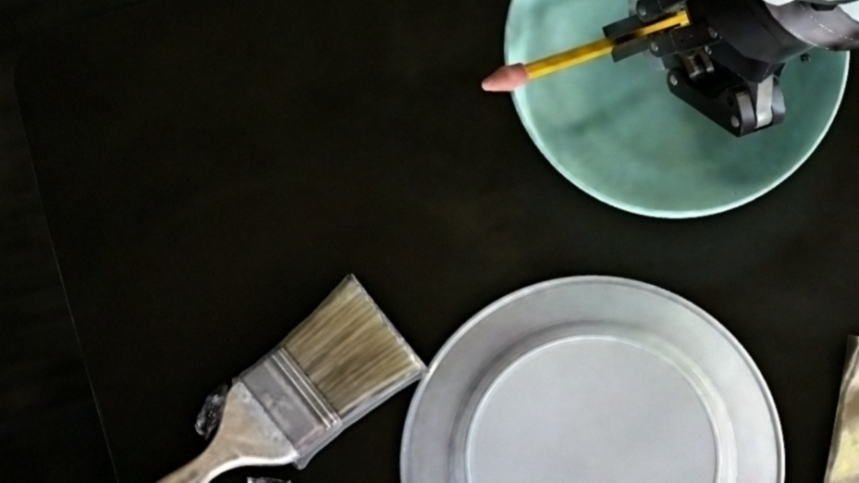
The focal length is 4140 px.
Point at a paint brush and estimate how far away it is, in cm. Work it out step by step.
Position in the image: (317, 375)
Edges: (246, 369), (314, 454)
Span in the image = sqrt((314 - 246)^2 + (454 - 369)^2) = 109 px
Actual span ≈ 5.4 cm
Depth = focal length * actual span / span in the image = 4140 * 5.4 / 109 = 205.1 cm
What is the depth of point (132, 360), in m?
2.06
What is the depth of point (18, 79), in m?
2.10
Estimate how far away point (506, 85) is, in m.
1.99
